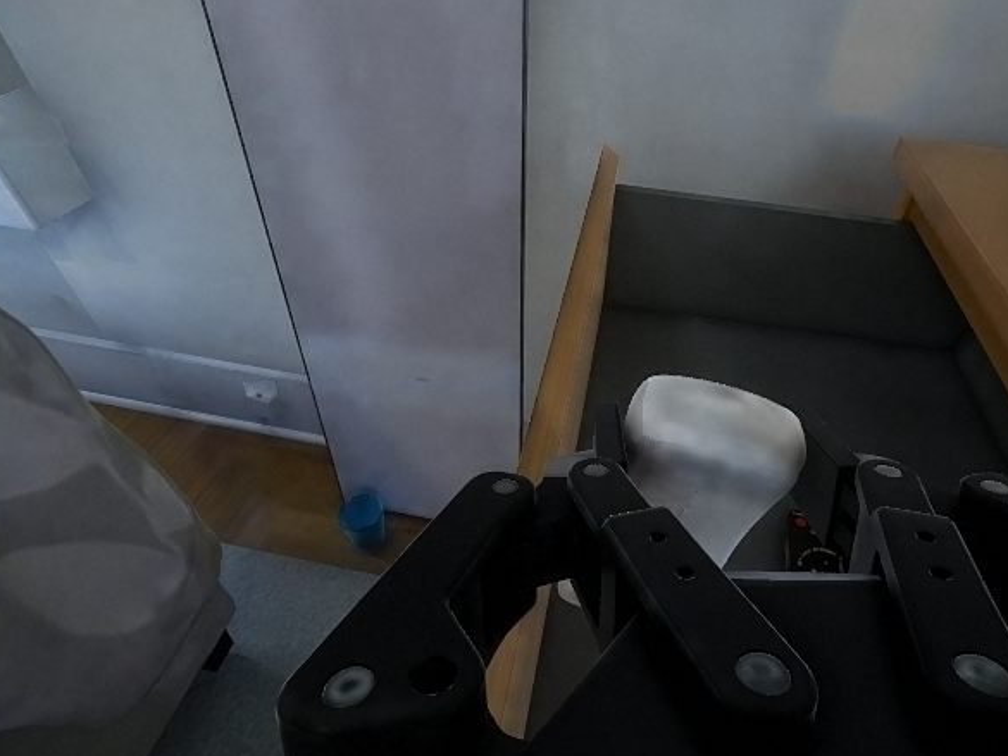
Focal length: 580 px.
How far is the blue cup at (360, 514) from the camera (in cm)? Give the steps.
Actual span ≈ 9.8 cm
Edges: (360, 494), (360, 551)
Span in the image = 551 − 494 = 57 px
Distance = focal length × actual span / span in the image = 580 × 9.8 / 57 = 99.7 cm
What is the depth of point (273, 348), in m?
1.053
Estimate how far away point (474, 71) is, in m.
0.588
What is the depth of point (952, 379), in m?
0.603
